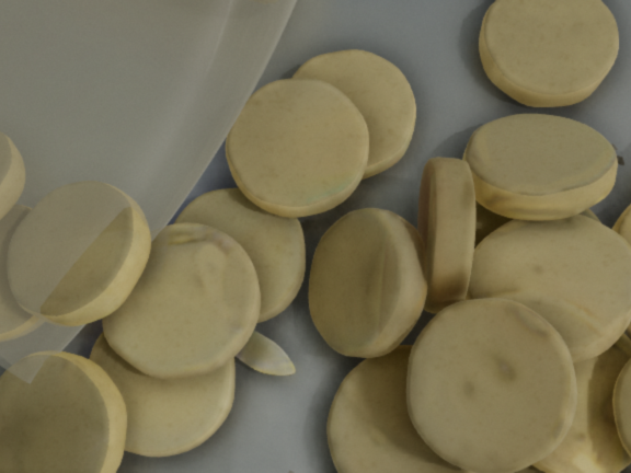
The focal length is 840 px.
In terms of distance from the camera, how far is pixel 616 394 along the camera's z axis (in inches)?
10.41

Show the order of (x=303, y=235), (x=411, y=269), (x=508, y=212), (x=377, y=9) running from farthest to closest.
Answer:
(x=377, y=9)
(x=303, y=235)
(x=508, y=212)
(x=411, y=269)

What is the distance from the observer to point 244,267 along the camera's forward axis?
29.1 centimetres

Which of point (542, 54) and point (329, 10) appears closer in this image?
point (542, 54)

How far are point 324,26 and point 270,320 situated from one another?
12.5cm

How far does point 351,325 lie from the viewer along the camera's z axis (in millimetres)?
282

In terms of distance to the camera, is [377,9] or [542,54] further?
[377,9]

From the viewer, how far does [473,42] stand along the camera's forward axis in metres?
0.342

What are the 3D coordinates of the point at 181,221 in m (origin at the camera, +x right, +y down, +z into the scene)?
(-0.050, -0.005, 0.310)

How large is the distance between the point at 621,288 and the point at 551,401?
4.9cm

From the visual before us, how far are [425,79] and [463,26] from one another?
0.094 feet

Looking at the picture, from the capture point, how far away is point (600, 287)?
0.272 meters

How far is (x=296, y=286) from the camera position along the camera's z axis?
304 millimetres

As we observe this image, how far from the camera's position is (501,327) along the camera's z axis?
256 mm

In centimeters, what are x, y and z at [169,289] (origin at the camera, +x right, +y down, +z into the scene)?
(-5.1, 1.8, 28.9)

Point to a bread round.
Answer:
(439, 177)

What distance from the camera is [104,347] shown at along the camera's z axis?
297mm

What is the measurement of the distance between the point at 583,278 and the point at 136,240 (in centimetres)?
14.8
